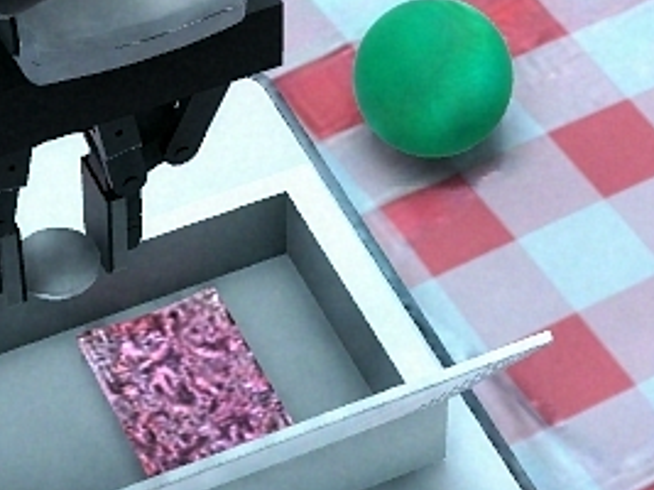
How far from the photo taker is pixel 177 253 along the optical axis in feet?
3.901

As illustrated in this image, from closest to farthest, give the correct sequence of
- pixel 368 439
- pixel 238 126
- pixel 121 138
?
1. pixel 121 138
2. pixel 368 439
3. pixel 238 126

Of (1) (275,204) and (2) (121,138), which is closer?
(2) (121,138)

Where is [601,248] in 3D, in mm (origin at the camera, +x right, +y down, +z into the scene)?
(106, 1, 1234)

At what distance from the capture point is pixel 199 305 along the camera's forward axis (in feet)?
3.928

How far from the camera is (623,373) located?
119.4cm

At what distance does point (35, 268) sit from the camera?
1.041m

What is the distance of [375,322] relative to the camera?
1.150 m

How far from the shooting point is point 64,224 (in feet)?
4.053

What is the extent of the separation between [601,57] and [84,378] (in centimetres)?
26.7

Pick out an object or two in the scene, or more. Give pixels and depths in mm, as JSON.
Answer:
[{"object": "small white disc", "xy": [69, 256], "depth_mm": 1044}, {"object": "green ball", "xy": [447, 52], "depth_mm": 1220}]

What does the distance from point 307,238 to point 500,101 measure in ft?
0.340

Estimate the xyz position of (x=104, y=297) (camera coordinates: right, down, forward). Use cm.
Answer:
(-8.3, 2.0, 118.8)

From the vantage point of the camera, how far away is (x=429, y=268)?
4.026ft

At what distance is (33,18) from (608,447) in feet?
1.296

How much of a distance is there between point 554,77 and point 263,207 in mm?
164

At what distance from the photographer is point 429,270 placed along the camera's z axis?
4.023 ft

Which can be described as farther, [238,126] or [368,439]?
[238,126]
